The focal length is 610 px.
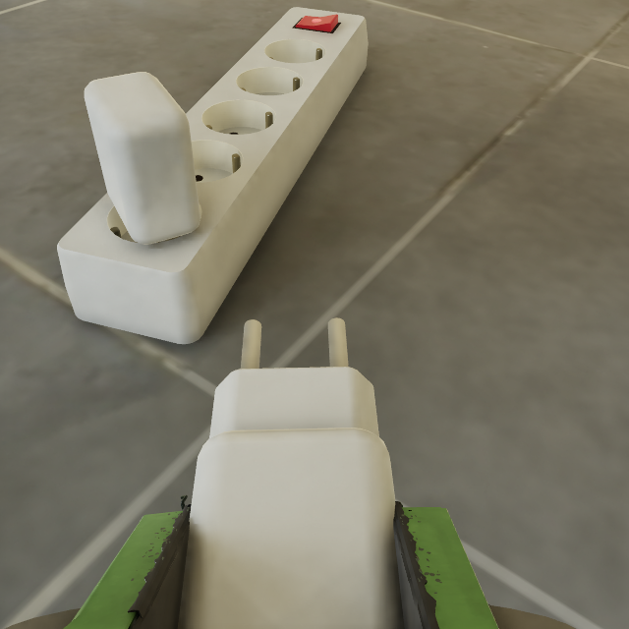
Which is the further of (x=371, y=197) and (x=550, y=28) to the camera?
(x=550, y=28)

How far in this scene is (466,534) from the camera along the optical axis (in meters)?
0.187

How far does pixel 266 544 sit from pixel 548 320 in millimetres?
199

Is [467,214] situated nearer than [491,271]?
No

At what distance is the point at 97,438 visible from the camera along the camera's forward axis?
0.681 feet

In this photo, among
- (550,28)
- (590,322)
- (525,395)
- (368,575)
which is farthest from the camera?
(550,28)

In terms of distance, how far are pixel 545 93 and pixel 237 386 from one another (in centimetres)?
37.8

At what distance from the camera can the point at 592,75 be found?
434 mm

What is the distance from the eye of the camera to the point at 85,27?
1.538 ft

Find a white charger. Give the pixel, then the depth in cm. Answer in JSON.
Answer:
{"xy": [133, 145], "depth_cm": 19.5}

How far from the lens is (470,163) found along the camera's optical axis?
0.343 m

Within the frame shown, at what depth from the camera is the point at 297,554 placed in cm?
8.7

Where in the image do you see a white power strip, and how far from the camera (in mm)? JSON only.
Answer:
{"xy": [294, 80], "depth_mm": 337}

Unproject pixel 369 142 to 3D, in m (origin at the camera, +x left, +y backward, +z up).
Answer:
(-0.032, -0.357, 0.101)

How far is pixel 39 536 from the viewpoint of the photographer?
0.183m

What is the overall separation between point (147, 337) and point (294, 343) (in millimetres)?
58

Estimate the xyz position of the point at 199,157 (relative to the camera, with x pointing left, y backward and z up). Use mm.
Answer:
(55, -288, 74)

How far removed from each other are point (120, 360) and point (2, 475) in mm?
56

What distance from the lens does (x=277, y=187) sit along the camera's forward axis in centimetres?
29.4
